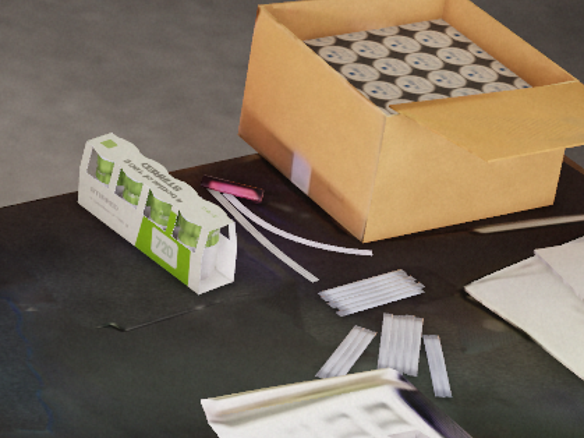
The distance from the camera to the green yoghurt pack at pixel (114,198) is 4.49 m.
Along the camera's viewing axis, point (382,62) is 4.76 m out.
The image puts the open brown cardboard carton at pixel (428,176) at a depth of 4.60 m.
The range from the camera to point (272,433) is 3.95 m.
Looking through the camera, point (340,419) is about 4.01 m away.
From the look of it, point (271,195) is 4.67 m from the camera.
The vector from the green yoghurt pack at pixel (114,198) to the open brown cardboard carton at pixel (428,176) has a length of 0.45 m.
